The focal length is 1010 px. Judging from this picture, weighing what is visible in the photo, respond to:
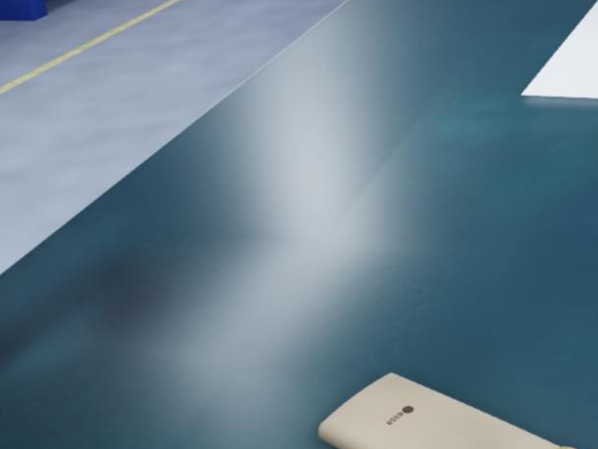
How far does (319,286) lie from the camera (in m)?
0.601

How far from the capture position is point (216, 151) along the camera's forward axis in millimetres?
817

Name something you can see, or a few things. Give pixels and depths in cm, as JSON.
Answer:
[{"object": "white sheet", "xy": [591, 67], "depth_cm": 87.5}]

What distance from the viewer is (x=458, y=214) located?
2.172ft

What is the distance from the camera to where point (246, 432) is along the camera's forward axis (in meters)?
0.486

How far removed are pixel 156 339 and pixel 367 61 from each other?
48.6cm

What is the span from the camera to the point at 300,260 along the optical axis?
634 mm

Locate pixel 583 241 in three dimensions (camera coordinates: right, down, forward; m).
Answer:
(0.172, 0.010, 0.607)

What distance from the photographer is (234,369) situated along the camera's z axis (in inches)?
21.07

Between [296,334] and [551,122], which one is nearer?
[296,334]

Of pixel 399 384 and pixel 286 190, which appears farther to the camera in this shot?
pixel 286 190

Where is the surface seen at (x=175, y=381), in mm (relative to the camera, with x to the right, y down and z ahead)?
(-65, 82, 533)

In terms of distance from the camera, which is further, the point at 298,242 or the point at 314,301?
the point at 298,242

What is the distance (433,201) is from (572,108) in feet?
0.622

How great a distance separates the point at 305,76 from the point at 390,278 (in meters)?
0.403

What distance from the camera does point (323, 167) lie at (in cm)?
76.0

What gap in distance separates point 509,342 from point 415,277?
8.8 cm

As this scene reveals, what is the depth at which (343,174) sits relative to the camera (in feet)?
2.441
